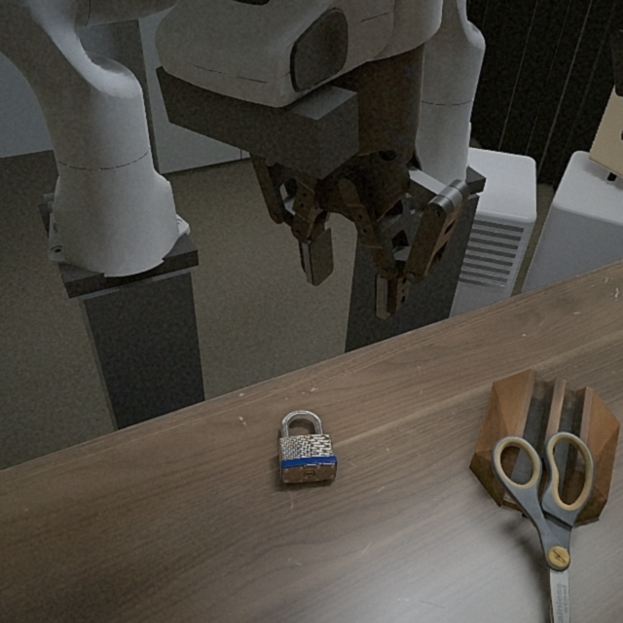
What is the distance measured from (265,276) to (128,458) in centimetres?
167.0

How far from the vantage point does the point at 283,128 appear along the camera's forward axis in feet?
0.752

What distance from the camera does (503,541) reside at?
0.519m

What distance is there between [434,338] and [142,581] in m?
0.413

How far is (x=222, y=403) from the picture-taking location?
62.4 cm

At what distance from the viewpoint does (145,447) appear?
57.8 centimetres

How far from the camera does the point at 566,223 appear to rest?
1642mm

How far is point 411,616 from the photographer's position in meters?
0.468

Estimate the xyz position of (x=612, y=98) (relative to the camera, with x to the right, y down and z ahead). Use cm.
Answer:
(82.3, -58.1, 162.5)

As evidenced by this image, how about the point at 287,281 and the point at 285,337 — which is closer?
the point at 285,337

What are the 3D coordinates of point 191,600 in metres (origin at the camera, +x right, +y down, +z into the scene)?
(-0.095, 0.228, 0.470)

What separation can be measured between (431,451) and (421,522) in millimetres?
80

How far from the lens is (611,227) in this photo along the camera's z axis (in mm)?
1590

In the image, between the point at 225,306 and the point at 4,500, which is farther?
the point at 225,306

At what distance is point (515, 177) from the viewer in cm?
159.8

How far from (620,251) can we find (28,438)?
5.545 ft

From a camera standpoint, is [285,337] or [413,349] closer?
[413,349]
